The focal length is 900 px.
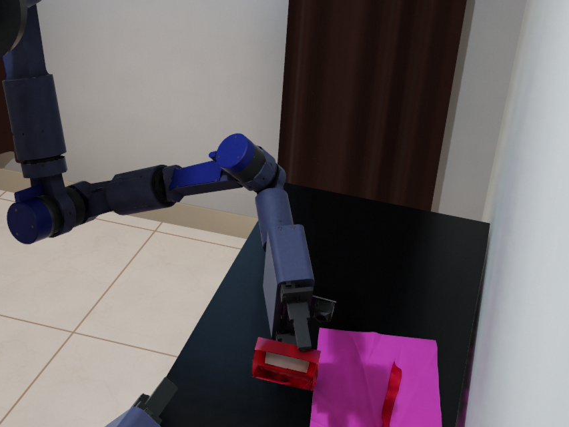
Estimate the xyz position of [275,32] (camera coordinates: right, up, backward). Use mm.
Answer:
(-28, 549, -2739)

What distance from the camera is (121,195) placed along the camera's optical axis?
1358mm

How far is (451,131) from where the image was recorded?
8.998 ft

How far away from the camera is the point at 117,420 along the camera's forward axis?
72.3 centimetres

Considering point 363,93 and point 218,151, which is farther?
point 363,93

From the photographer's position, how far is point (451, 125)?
2.734 metres

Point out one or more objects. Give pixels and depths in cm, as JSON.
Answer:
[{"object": "red box lid", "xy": [277, 369], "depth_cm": 114.8}]

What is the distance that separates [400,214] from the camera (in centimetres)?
184.7

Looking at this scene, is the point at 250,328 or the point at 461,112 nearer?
the point at 250,328

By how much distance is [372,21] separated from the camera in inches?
100.88

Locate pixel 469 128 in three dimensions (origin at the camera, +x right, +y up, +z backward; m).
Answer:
(0.560, 0.258, -2.723)

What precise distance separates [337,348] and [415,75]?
52.13 inches

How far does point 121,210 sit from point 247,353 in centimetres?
30.1

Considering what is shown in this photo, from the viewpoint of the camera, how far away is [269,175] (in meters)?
1.244

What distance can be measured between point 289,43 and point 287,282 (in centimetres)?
168.3

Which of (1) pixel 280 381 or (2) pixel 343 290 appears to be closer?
(1) pixel 280 381

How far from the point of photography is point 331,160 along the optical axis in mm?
2801

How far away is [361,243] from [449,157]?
44.51 inches
